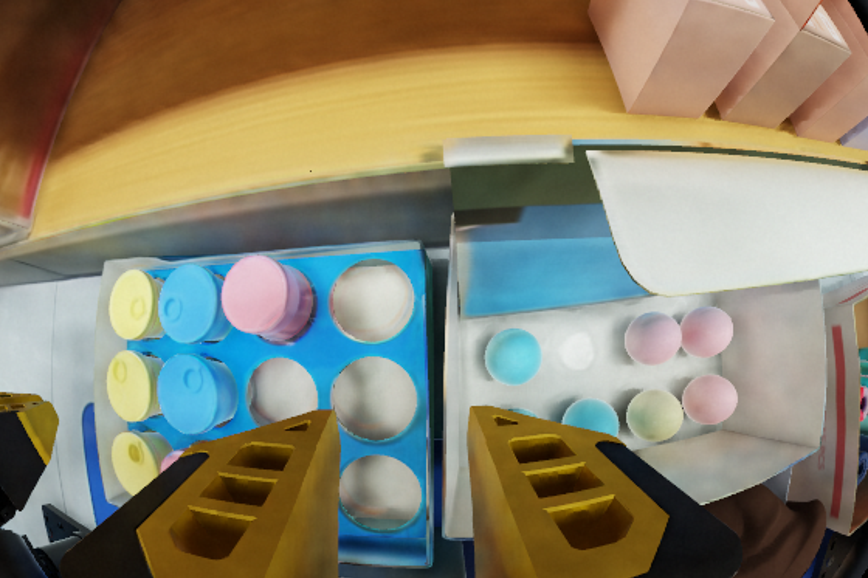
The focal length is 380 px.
fingertip aim correction toward the peach box at (690, 22): Right 7.6cm, up 10.3cm.
the peach box at (690, 22) distance from lens: 6.7cm.
the blue cylinder at (179, 302) L/R of the jaws: Left.
side shift to align with the pink cylinder at (285, 298): Left 5.8cm.
TCP to the pink cylinder at (285, 298) along tool axis: 9.7cm.
